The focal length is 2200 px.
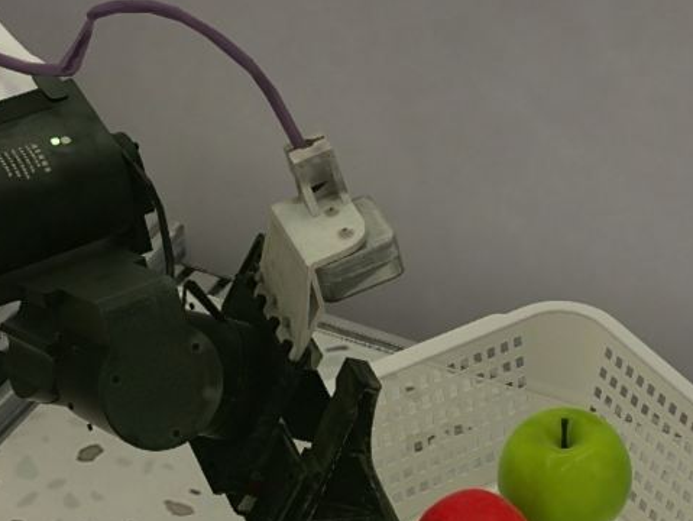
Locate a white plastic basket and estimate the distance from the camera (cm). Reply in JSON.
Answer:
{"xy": [564, 375], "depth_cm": 135.0}

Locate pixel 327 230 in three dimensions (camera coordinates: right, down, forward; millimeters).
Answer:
(-9, -14, 1001)

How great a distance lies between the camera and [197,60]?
1.507 m

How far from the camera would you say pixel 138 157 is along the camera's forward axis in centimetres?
99.4

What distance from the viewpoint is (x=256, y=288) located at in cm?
105.6

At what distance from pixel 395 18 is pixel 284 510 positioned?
478 millimetres

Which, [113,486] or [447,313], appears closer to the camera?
[113,486]

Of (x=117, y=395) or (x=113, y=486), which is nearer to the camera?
(x=117, y=395)

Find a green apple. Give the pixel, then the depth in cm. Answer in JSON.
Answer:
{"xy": [564, 447], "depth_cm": 129.0}

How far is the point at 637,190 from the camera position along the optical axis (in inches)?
54.52

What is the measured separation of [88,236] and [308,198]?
10.3cm

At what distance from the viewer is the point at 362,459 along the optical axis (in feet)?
3.379

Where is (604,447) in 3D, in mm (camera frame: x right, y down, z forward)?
(149, 109, 1274)

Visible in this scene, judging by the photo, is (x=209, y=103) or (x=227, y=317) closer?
(x=227, y=317)

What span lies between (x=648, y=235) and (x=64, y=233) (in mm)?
532

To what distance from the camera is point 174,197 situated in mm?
1590

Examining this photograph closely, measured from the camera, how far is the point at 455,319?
1.519 meters

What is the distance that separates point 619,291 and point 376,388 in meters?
0.473

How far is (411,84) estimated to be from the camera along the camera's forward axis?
1428 mm
